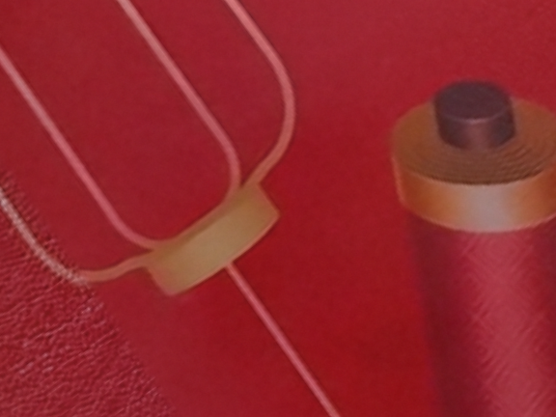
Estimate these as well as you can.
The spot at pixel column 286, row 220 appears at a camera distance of 24.0 cm.
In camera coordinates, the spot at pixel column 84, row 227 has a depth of 24.7 cm.
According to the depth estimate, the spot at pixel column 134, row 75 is 24.6 cm from the camera.
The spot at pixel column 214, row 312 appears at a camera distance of 24.2 cm.
